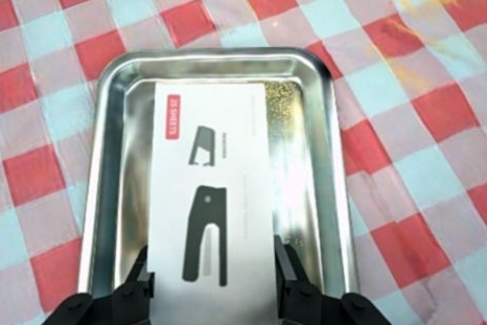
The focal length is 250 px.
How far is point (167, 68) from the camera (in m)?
0.204
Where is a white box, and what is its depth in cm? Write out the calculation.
Location: (191, 160)
Opposite edges: (149, 216), (271, 211)
Span in pixels = √((271 − 149)² + (216 − 211)²) = 122 px
Physical span ≈ 5.8 cm
Depth = focal length × physical span ÷ span in pixels = 250 × 5.8 ÷ 122 = 11.9 cm
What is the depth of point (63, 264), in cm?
18.3
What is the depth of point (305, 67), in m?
0.200
